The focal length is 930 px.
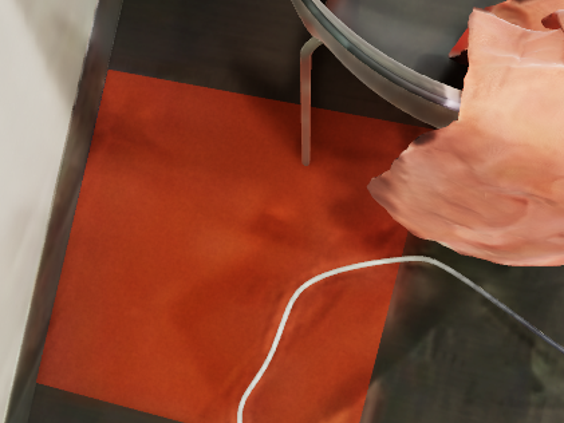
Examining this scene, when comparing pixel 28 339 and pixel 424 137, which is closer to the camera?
pixel 424 137

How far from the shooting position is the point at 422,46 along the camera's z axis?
1.169 meters

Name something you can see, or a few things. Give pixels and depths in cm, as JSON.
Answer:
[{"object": "pink cloth", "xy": [512, 182], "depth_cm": 82.6}]

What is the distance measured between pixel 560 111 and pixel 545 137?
2.3 cm

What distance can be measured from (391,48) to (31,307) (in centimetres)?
79.1

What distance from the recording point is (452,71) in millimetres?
1163

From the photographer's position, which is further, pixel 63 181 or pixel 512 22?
pixel 63 181

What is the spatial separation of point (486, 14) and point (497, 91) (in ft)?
0.560

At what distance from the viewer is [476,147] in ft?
2.628

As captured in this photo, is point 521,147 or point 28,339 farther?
point 28,339

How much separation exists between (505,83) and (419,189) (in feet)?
0.649

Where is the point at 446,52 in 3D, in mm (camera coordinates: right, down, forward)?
(200, -193, 1167)

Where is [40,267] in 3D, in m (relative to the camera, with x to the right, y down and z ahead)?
(-0.419, 0.096, 1.587)

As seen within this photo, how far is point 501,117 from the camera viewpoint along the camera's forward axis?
0.770 meters

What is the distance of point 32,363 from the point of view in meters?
1.630

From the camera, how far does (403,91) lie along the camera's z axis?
0.997 m

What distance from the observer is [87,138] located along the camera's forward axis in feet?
5.508

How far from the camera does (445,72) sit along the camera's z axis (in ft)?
3.816
